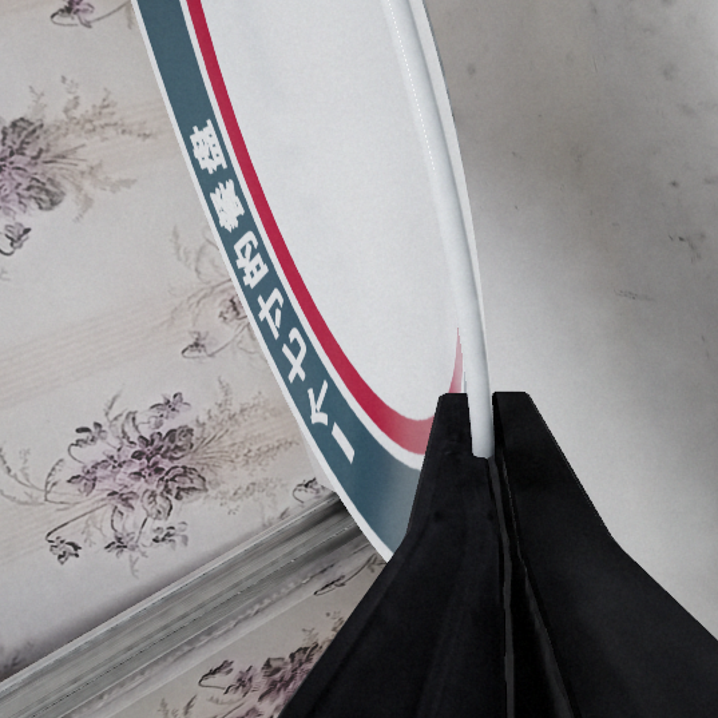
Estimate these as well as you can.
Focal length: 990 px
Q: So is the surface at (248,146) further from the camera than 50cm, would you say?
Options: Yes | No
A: No
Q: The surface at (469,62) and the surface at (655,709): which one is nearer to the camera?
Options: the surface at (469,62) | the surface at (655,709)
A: the surface at (655,709)
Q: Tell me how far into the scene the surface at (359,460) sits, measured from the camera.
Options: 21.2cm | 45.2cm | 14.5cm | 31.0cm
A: 21.2cm
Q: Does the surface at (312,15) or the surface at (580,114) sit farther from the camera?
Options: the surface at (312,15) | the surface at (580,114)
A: the surface at (580,114)
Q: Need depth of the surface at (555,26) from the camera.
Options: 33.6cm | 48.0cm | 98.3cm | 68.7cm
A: 33.6cm
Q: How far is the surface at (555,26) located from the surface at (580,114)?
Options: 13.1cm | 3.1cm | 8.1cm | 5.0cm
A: 3.1cm
